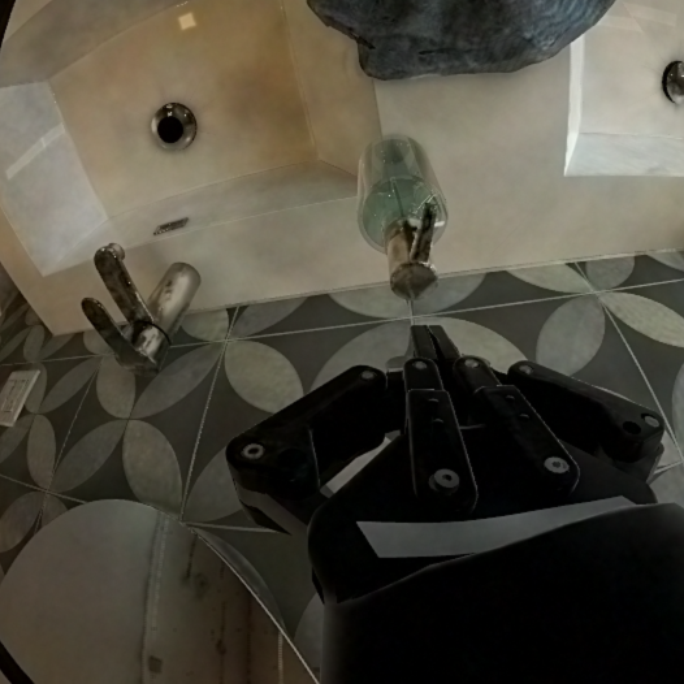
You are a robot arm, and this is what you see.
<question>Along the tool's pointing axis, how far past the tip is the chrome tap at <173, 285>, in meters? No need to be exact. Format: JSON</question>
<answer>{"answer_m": 0.23}</answer>
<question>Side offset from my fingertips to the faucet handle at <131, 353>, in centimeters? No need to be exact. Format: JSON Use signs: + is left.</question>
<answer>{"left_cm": 26}</answer>
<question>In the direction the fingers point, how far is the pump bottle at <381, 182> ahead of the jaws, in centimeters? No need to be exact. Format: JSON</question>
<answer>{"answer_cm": 11}</answer>
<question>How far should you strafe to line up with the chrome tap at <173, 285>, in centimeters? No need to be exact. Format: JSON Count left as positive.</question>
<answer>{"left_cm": 25}</answer>
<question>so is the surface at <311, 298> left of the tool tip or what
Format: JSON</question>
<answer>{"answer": true}</answer>
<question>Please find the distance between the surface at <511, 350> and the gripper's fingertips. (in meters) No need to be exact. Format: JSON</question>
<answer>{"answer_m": 0.21}</answer>
